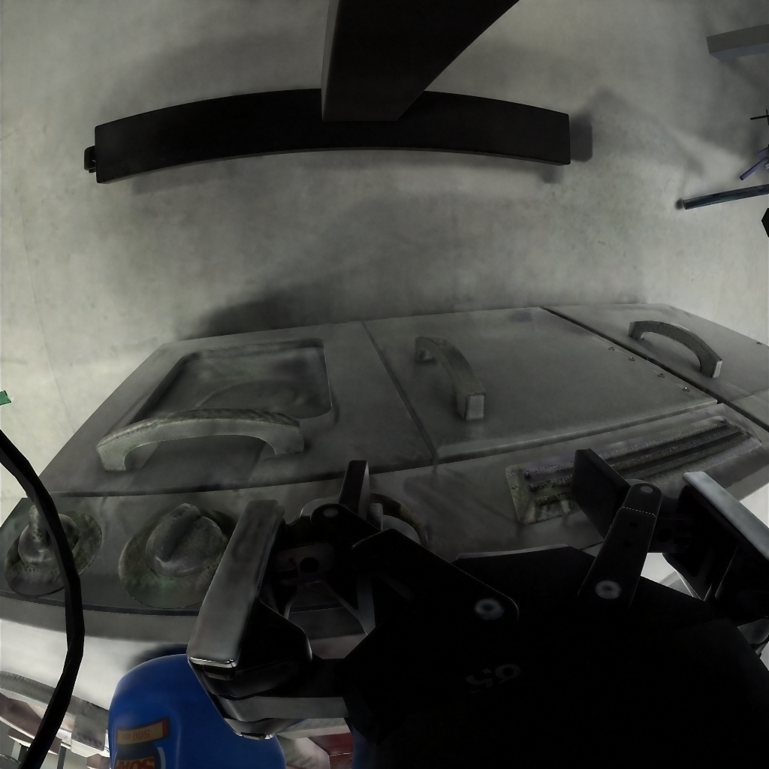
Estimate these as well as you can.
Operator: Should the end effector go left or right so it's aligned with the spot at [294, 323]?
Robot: left
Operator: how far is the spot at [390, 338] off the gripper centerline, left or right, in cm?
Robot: 3.8 cm to the left
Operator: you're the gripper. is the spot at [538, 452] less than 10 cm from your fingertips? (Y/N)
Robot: Y
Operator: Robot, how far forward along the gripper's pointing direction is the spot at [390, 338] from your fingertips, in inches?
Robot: 9.5 in
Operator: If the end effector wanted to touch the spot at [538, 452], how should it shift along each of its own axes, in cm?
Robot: 4.5 cm to the right, 1.0 cm down, 3.3 cm forward
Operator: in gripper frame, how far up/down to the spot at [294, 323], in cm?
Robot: 2.8 cm up
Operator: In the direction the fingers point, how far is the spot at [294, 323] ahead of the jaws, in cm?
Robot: 34.3 cm
